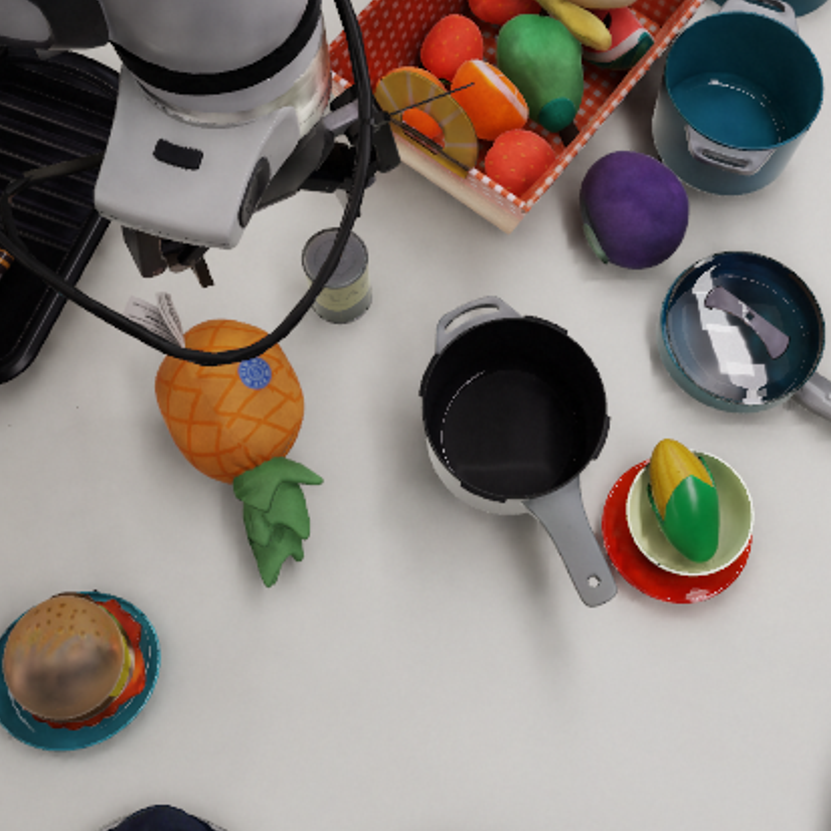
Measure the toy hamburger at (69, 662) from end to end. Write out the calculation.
True span ≈ 8.1 cm
Endpoints: (18, 703), (130, 615)
Apparent span = √((130 − 18)² + (703 − 615)²) = 142 px
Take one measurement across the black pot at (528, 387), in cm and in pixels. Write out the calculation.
True span ≈ 10.6 cm
Endpoints: (428, 455), (601, 449)
Apparent span = √((601 − 428)² + (455 − 449)²) = 173 px
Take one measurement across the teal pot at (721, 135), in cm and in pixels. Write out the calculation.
True span ≈ 11.6 cm
Endpoints: (668, 52), (805, 134)
Apparent span = √((805 − 668)² + (134 − 52)²) = 160 px
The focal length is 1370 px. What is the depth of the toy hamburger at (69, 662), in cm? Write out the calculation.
Distance = focal length × true span / apparent span = 1370 × 8.1 / 142 = 78.1 cm
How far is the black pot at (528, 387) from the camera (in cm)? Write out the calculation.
Distance = focal length × true span / apparent span = 1370 × 10.6 / 173 = 83.9 cm
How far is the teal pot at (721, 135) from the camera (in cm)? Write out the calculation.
Distance = focal length × true span / apparent span = 1370 × 11.6 / 160 = 99.3 cm
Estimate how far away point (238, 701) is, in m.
0.837
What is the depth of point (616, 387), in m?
0.944
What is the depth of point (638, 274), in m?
0.980
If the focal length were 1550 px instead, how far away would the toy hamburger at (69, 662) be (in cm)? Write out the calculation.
Distance = focal length × true span / apparent span = 1550 × 8.1 / 142 = 88.4 cm
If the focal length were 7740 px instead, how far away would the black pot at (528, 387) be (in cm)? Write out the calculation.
Distance = focal length × true span / apparent span = 7740 × 10.6 / 173 = 474.2 cm
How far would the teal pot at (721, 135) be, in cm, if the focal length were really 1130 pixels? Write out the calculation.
Distance = focal length × true span / apparent span = 1130 × 11.6 / 160 = 81.9 cm
